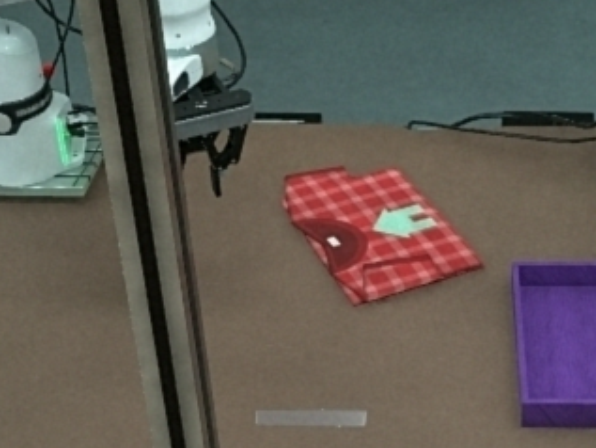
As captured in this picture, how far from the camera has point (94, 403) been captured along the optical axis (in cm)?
163.9

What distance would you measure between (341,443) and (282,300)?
29.5cm

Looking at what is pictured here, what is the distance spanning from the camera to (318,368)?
166.4 centimetres

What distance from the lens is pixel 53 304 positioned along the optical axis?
1.818m

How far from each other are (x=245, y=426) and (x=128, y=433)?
14.2 centimetres

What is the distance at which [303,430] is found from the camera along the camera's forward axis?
1571mm

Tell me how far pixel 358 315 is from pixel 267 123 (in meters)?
0.558

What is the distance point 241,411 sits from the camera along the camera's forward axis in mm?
1607

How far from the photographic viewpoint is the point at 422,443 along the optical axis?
153.7 centimetres

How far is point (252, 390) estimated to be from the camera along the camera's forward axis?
1637 mm

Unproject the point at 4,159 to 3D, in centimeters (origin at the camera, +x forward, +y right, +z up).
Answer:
(201.5, -45.4, 10.1)

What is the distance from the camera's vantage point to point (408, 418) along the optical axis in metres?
1.573

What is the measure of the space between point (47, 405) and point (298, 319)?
346 mm

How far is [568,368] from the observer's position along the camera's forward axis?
63.82 inches

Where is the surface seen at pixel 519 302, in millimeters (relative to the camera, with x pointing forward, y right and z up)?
(1682, 290, -102)

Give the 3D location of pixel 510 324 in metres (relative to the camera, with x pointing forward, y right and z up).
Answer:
(1.707, 0.282, -0.133)
